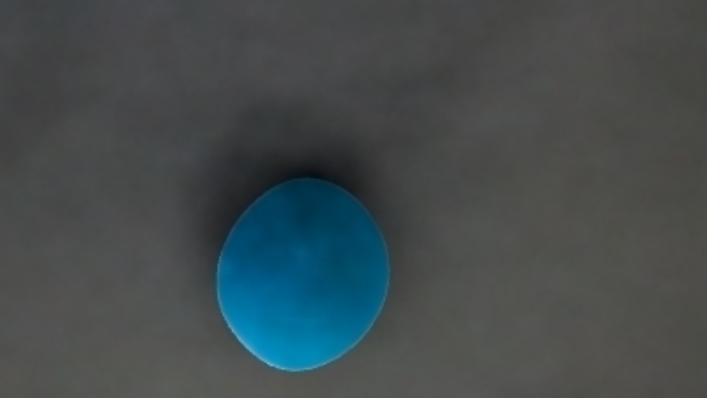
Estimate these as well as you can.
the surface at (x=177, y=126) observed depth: 14.0 centimeters.
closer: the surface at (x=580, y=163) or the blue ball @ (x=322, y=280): The blue ball @ (x=322, y=280).
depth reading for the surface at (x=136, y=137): 14.0 centimeters.
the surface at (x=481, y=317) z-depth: 16.0 centimeters.
